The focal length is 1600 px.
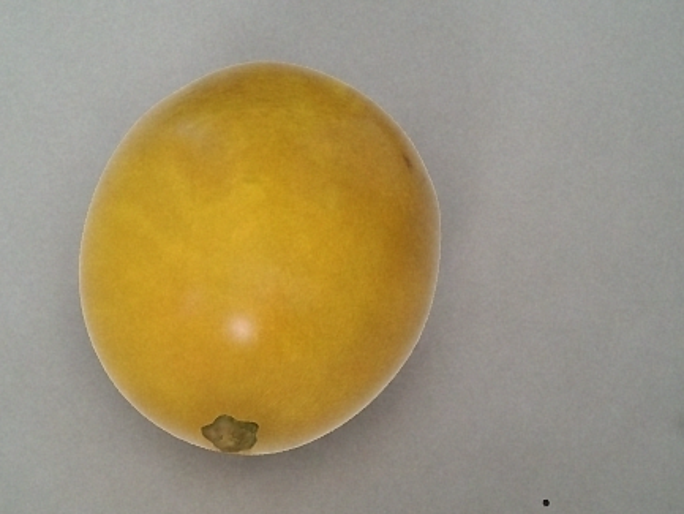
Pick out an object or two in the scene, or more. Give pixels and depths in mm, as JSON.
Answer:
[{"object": "yellow lemon", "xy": [285, 192], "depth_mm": 233}]

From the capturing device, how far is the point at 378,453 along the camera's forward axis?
0.270 meters

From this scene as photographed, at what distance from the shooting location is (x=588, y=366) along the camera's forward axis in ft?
0.940

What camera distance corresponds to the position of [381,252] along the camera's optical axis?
0.239 metres

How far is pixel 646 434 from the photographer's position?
278 millimetres

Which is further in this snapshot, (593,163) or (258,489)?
(593,163)

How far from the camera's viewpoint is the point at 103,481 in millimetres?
262

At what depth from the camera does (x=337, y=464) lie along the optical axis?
268 millimetres

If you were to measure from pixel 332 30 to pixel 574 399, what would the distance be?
103 mm

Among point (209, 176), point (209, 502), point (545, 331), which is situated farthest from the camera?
point (545, 331)

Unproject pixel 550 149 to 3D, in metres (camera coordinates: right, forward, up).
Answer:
(0.042, 0.322, 0.022)

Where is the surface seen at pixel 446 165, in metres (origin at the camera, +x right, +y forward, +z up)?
(0.021, 0.317, 0.018)

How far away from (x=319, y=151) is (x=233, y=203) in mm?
16

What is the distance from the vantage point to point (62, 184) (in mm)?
305

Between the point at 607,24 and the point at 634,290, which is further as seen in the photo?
the point at 607,24

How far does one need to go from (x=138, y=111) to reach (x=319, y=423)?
10.1cm

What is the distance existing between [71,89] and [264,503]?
105 mm

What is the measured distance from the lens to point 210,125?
240 mm
